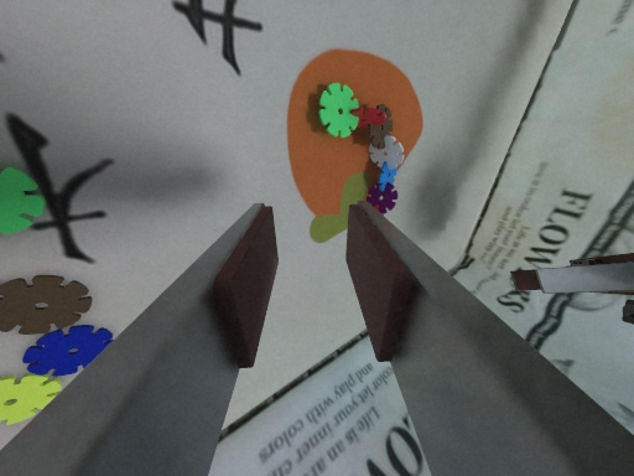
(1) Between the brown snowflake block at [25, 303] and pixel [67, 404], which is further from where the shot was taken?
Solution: the brown snowflake block at [25, 303]
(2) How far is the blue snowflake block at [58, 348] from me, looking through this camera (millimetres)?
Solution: 108 mm
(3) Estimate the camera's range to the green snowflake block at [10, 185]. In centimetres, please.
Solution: 7.9 cm
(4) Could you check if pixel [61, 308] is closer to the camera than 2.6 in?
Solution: no
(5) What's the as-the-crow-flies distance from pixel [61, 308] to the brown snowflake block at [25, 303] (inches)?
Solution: 0.5 in
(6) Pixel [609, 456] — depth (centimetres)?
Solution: 1.4 cm
